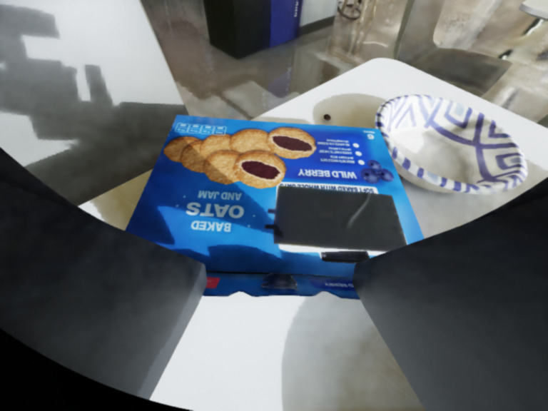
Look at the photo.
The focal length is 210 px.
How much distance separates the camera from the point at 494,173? roughly 0.218 m
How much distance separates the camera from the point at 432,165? roughly 0.244 m
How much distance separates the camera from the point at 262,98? roughly 1.630 m
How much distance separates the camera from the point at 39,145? roughly 0.332 m
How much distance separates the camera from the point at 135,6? roughly 0.323 m
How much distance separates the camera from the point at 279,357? roughly 0.140 m
